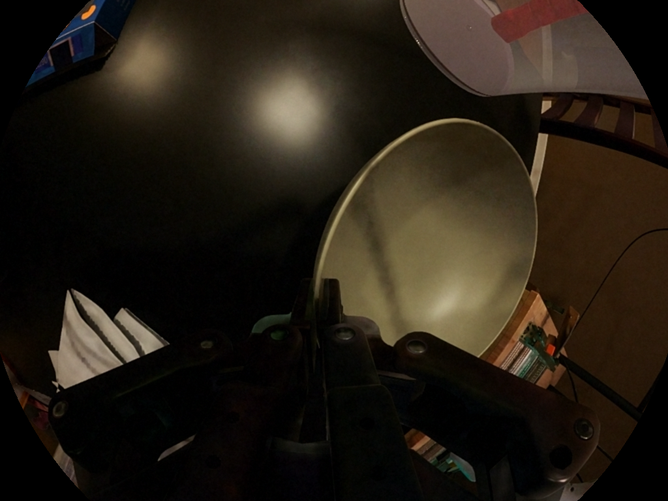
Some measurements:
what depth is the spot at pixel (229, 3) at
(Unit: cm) 10 centimetres
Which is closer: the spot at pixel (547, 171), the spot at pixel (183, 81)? the spot at pixel (183, 81)
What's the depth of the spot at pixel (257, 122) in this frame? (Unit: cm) 14 centimetres
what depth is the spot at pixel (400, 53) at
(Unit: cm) 15 centimetres
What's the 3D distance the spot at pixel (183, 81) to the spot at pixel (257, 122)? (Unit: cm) 7 centimetres
